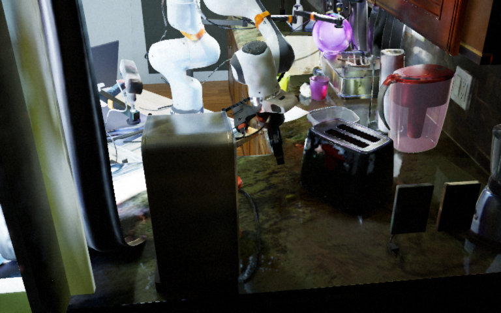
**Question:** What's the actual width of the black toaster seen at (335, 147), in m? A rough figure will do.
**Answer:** About 0.3 meters.

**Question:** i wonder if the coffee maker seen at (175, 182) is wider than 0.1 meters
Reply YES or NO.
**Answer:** YES.

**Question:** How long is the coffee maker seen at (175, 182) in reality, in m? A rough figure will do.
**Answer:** About 0.4 meters.

